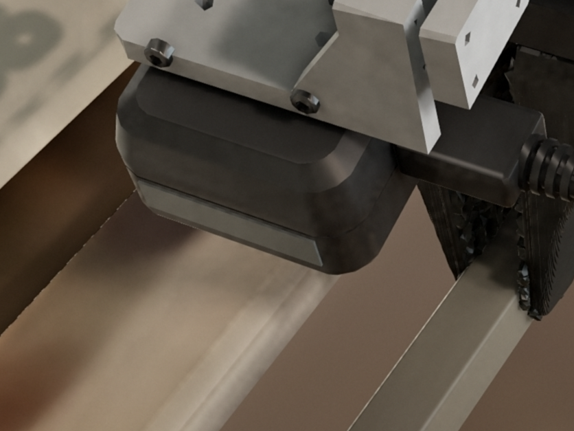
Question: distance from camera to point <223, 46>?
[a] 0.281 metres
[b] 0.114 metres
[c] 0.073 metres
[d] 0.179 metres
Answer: a

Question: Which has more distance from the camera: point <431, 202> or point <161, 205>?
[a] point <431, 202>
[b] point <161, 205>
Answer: a

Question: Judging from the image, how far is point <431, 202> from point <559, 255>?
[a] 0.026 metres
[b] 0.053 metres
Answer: a

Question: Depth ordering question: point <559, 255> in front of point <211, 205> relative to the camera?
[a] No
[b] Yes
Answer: a

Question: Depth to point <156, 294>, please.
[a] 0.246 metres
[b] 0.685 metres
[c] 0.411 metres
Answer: c

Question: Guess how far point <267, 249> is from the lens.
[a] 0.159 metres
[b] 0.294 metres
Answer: b

